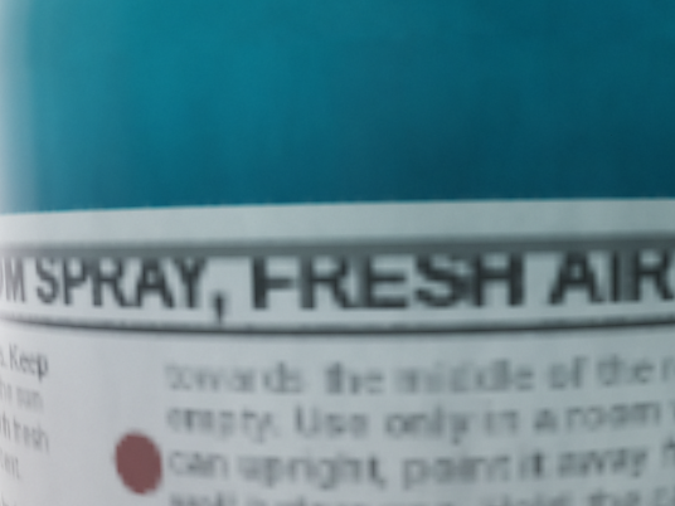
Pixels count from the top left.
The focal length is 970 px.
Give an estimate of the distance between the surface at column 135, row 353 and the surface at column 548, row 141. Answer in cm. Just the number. 2.3
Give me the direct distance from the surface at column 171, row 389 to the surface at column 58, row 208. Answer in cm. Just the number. 1.2
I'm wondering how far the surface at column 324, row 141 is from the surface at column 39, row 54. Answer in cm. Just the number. 1.8
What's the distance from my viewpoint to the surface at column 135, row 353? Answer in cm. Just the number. 5.1
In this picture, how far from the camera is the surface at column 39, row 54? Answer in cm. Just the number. 5.4
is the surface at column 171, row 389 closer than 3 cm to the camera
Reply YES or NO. NO
